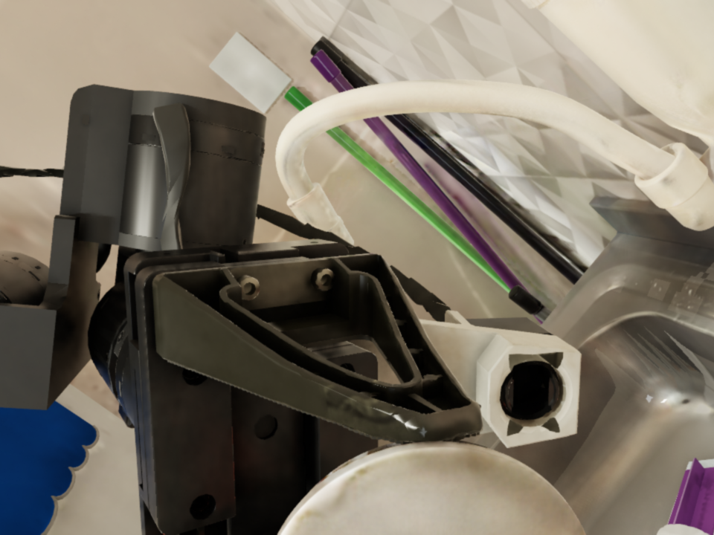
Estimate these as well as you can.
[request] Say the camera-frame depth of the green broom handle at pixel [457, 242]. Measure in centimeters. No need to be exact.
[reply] 111
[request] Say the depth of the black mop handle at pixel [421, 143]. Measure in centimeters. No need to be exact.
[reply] 99
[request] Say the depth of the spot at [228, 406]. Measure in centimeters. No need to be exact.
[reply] 16
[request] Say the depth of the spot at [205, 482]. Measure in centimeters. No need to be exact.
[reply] 16
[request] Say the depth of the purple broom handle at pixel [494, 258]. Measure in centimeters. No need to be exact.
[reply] 104
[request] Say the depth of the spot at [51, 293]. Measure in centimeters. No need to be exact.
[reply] 23
